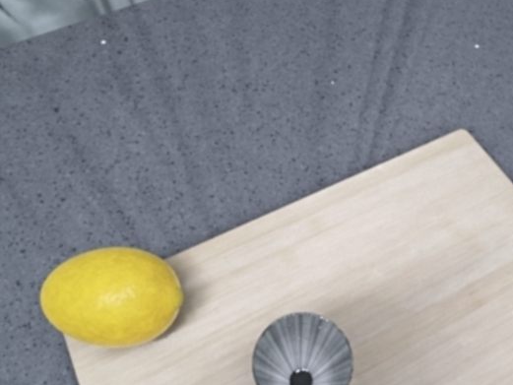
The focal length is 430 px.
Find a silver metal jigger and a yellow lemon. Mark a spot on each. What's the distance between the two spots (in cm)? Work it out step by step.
Silver metal jigger: at (309, 378), depth ~ 24.6 cm
Yellow lemon: at (137, 292), depth ~ 26.0 cm
Gap in the image plane ~ 11.3 cm
Depth gap = 26.0 - 24.6 = 1.4 cm
Total distance = sqrt(gap in the image plane**2 + depth gap**2) = sqrt(11.3**2 + 1.4**2) = 11.4 cm
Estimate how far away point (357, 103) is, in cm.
44.2
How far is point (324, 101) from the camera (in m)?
0.441
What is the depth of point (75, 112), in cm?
42.1
